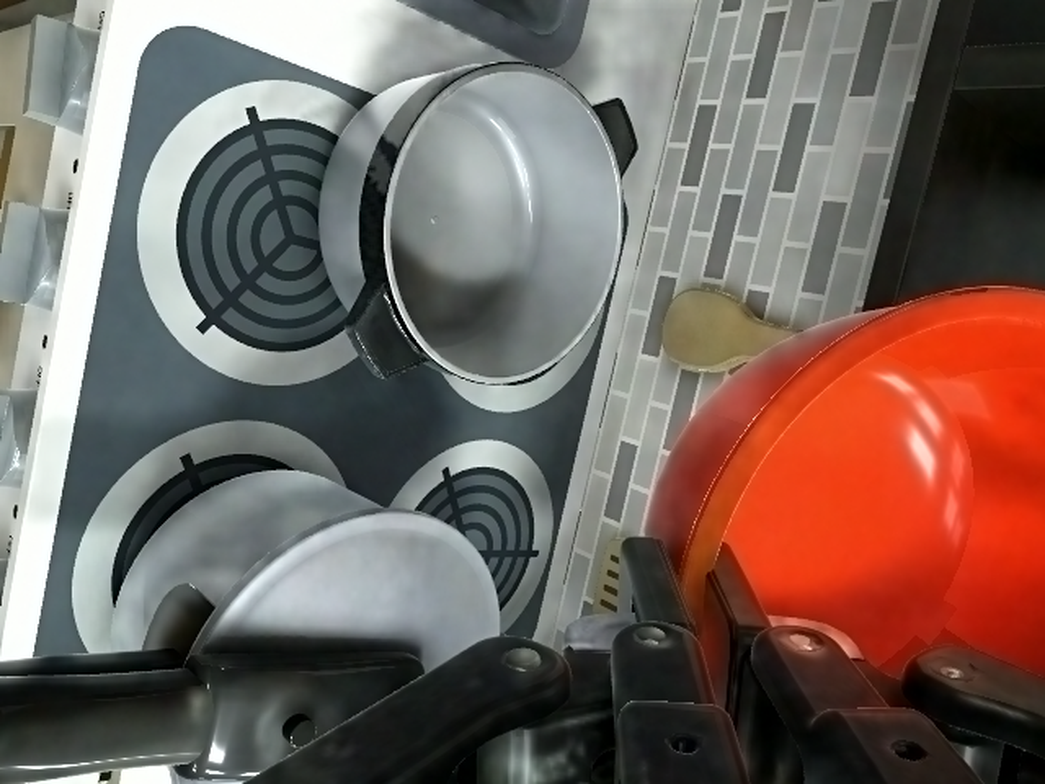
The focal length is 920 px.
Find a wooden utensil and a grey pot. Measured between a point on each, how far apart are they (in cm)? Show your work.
Wooden utensil: at (719, 338), depth ≈ 44.5 cm
Grey pot: at (451, 276), depth ≈ 41.3 cm
Offset in the image plane ≈ 13.0 cm
Depth offset = 44.5 - 41.3 = 3.2 cm
Total distance = √(offset in the image plane² + depth offset²) = √(13.0² + 3.2²) = 13.4 cm
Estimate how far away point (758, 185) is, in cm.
44.9
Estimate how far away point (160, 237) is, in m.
0.329
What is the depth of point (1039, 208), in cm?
32.2
